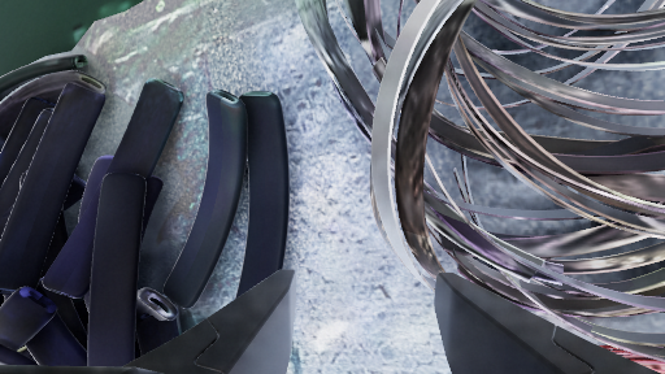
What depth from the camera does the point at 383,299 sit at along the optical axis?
0.225m

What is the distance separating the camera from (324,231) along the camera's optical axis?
23.5cm

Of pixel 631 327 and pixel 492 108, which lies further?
pixel 631 327

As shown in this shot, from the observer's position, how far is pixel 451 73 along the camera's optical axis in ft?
0.477

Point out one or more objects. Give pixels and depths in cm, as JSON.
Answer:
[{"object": "dark flattened tube", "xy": [276, 199], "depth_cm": 23.5}, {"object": "dark sleeve", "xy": [107, 318], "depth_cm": 23.6}]

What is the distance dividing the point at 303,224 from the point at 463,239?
0.107m

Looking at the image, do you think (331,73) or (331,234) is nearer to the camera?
(331,73)

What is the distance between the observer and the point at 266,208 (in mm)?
238

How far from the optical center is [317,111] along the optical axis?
230mm

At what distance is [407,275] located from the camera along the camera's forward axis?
0.716ft

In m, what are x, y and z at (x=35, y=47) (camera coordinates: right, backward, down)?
(-0.245, -0.337, -0.115)

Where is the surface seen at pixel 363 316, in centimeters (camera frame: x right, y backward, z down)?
(1.7, -23.0, 7.3)

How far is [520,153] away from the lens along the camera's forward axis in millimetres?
134

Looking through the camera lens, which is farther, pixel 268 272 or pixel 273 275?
pixel 268 272

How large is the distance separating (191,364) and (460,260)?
0.424ft

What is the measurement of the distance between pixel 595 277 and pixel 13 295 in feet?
0.996

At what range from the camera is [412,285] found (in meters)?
0.218

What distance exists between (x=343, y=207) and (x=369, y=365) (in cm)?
9.1
